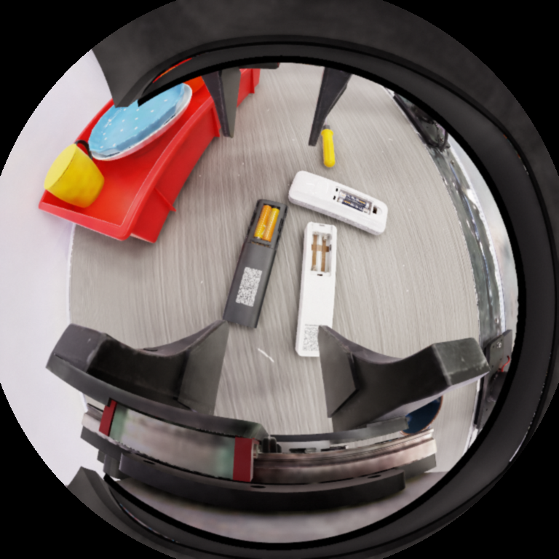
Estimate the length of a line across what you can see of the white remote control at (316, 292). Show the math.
Actual size ≈ 14.8 cm
Edge pixels: (312, 356), (322, 224)
Apparent size = √((322 − 312)² + (356 − 224)²) = 132 px
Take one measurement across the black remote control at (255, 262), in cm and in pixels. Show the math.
Actual size ≈ 4.0 cm
Edge pixels: (238, 257), (272, 267)
Apparent size = √((272 − 238)² + (267 − 257)²) = 35 px
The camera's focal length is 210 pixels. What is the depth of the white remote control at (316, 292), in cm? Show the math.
Depth = focal length × actual size ÷ apparent size = 210 × 14.8 ÷ 132 = 23.5 cm
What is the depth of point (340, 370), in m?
0.094
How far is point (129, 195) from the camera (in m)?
0.243
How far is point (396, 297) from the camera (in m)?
0.241
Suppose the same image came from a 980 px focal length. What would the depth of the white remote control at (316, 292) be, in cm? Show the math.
Depth = focal length × actual size ÷ apparent size = 980 × 14.8 ÷ 132 = 109.9 cm
